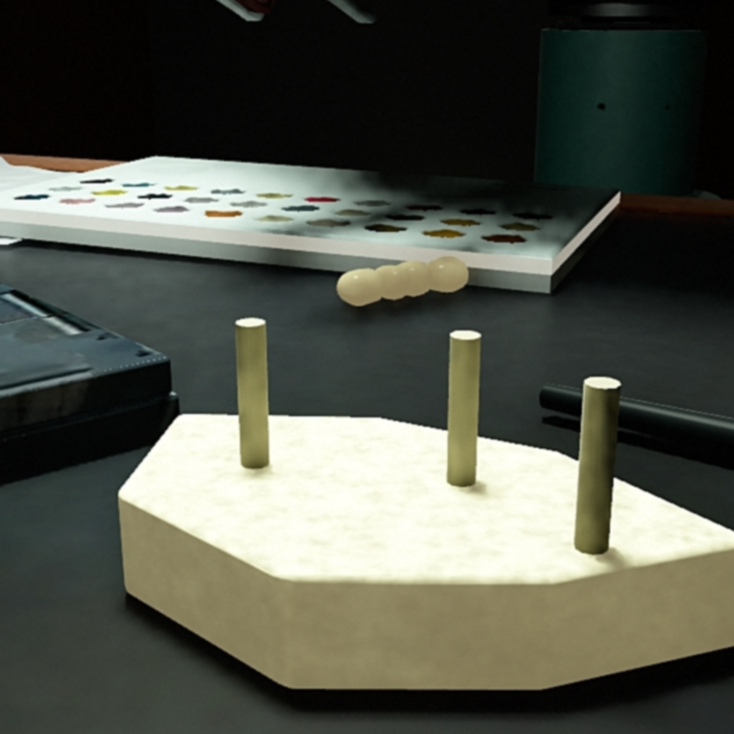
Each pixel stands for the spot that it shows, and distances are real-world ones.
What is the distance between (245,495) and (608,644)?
3.6 centimetres

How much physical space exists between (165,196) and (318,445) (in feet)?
0.60

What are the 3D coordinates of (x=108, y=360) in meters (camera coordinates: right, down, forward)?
(-0.034, -0.001, 0.141)

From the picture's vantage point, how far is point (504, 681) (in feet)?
0.30

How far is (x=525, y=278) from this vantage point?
218 millimetres

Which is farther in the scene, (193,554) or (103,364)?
(103,364)

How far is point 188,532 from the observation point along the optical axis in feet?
0.31

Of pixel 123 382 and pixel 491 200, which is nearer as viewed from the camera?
pixel 123 382

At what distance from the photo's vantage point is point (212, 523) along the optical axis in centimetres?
9.6

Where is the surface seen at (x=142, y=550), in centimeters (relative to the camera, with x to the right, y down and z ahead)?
(-2.1, 1.7, 10.2)

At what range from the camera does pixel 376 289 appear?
20.7 cm

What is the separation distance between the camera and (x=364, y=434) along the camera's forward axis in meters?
0.12

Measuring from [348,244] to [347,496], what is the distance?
134 millimetres

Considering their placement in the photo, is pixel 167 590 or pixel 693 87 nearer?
pixel 167 590

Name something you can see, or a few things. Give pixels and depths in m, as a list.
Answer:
- white colour palette [121,211]: 0.254 m
- ivory dental bridge [431,276]: 0.215 m
- thin black paint brush [658,424]: 0.140 m
- pegged hexagonal block [259,513]: 0.098 m

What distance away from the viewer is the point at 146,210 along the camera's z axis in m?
0.26

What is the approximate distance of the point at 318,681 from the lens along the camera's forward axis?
9.1 cm
